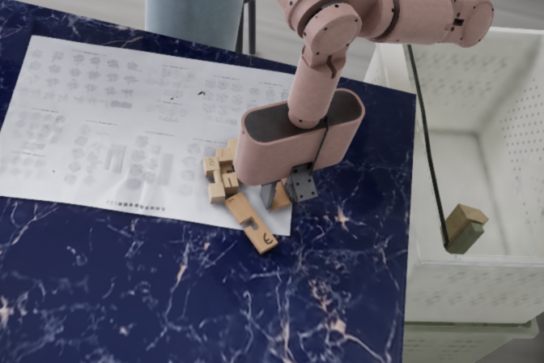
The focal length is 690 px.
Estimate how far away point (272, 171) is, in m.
0.838
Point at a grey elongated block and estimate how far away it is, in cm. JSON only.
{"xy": [470, 237], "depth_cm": 119.2}
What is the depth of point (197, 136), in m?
1.014
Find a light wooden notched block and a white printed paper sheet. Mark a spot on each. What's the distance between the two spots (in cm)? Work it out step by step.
Light wooden notched block: pixel (266, 243), depth ≈ 92.3 cm
White printed paper sheet: pixel (141, 145), depth ≈ 99.3 cm
Offset across the image ≈ 22.1 cm
Depth offset = 99.3 − 92.3 = 7.0 cm
Total distance = √(offset across the image² + depth offset²) = √(22.1² + 7.0²) = 23.2 cm
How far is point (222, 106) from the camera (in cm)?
104.8
